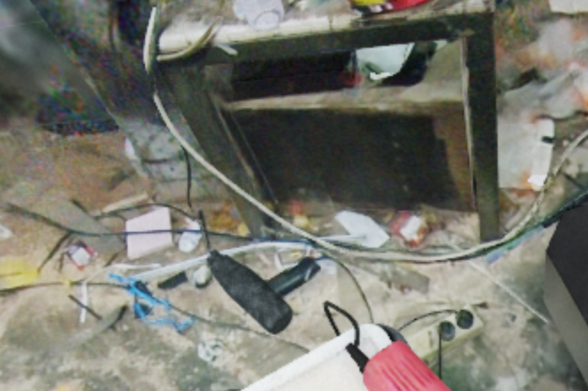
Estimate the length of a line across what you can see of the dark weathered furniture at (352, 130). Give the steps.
True span ≈ 47.5 cm
Endpoints: (244, 137), (469, 124)
Span in the image = √((469 − 244)² + (137 − 124)²) = 225 px
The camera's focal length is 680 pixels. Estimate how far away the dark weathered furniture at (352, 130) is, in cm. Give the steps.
Distance = focal length × true span / span in the image = 680 × 47.5 / 225 = 143.6 cm
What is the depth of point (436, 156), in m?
1.41
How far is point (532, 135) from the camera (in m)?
1.60
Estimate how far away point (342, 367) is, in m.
0.73
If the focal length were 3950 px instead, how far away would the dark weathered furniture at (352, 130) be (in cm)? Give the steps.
Distance = focal length × true span / span in the image = 3950 × 47.5 / 225 = 833.9 cm
